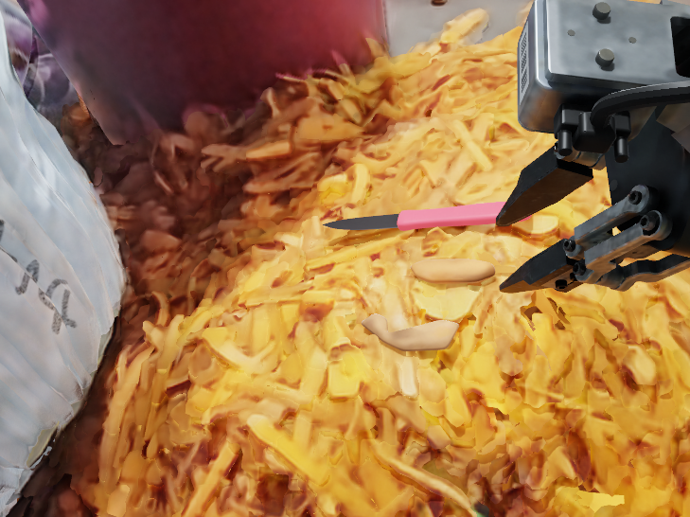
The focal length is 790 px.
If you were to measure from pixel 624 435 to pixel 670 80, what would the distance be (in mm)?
366

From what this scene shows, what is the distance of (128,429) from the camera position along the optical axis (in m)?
0.68

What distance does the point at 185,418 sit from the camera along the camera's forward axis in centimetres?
60.2

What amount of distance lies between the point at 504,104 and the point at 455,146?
81 millimetres

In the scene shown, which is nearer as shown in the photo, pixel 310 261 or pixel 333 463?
pixel 333 463

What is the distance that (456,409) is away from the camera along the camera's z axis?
0.49 meters

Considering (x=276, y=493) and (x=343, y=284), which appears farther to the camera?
(x=343, y=284)

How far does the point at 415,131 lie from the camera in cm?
71.0

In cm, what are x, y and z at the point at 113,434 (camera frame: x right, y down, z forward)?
(-20.7, 15.7, 69.8)

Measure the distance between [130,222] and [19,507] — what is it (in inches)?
12.83

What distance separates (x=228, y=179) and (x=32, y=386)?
0.30m

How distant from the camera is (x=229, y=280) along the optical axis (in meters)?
0.73

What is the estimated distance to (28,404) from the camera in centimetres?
64.6

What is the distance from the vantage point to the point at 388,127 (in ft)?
2.50

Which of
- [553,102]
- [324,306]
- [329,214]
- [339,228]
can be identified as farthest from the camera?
[329,214]

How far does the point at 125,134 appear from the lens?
90.9cm

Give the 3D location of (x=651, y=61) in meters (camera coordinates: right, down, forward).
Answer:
(0.098, -0.063, 0.252)
